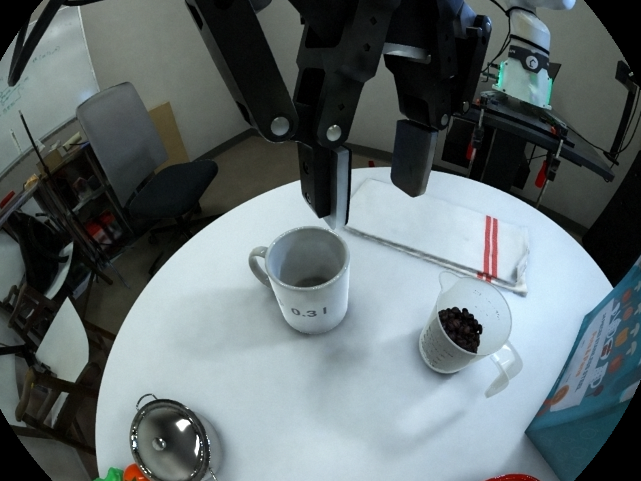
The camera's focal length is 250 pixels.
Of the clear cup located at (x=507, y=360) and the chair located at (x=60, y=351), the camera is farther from the chair.
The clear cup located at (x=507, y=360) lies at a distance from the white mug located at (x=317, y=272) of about 9.5 inches.
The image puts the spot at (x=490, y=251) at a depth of 12.9 inches.
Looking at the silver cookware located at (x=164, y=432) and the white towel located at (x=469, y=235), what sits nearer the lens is the silver cookware.
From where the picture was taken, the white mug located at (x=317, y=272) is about 12.4 inches away.
